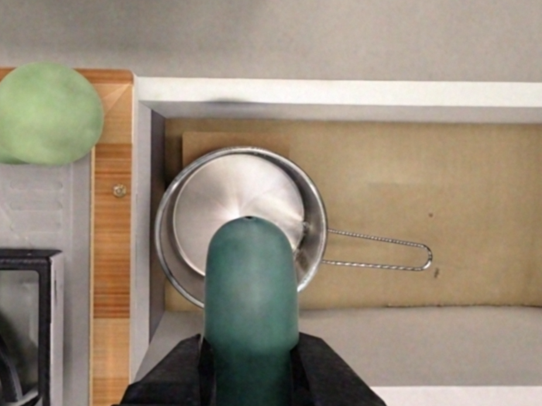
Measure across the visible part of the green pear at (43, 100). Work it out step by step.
Real size: about 3.9 cm
Edge pixels: (42, 165), (45, 61)
Size in the image = sqrt((45 - 42)^2 + (165 - 61)^2) = 104 px
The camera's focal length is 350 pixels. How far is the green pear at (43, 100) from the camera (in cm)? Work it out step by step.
Depth = focal length * real size / size in the image = 350 * 3.9 / 104 = 13.1 cm
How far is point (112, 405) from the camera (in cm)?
6.1
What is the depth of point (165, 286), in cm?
27.0
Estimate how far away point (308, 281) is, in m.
0.205
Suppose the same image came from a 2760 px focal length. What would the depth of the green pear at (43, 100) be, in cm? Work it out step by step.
Depth = focal length * real size / size in the image = 2760 * 3.9 / 104 = 103.5 cm
